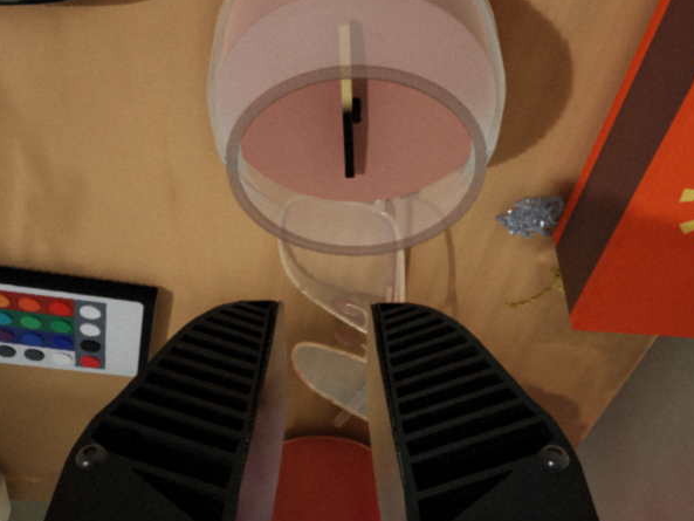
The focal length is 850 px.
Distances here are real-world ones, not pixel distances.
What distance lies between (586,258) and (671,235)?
3.0 centimetres

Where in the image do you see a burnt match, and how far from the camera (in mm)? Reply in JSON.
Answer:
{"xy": [349, 135], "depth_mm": 196}

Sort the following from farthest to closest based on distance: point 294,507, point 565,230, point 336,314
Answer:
point 294,507, point 336,314, point 565,230

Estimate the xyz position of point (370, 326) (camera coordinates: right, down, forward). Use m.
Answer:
(0.004, 0.011, 0.142)

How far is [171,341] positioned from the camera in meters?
0.130

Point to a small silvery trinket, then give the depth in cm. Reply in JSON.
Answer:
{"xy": [529, 213], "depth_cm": 26.8}

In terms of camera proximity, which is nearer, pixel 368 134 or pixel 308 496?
pixel 368 134

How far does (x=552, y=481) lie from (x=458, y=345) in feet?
0.093

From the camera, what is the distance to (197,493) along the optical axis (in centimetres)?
10.6

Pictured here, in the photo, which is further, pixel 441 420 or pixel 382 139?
pixel 382 139

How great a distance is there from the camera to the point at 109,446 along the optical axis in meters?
0.118

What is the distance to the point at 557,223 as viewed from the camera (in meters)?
0.276

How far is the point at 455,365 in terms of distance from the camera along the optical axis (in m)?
0.126

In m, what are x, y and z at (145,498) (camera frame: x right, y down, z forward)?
(-0.025, 0.029, 0.104)

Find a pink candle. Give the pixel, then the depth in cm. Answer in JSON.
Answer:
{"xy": [404, 28], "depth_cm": 16.4}

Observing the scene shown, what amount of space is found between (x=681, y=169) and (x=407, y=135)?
0.066 metres

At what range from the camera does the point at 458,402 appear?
0.119 metres

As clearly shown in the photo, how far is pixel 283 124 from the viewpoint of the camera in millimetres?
199

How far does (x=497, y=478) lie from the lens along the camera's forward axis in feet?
0.357

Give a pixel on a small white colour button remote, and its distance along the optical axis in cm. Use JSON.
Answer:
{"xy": [19, 320], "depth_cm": 30.7}
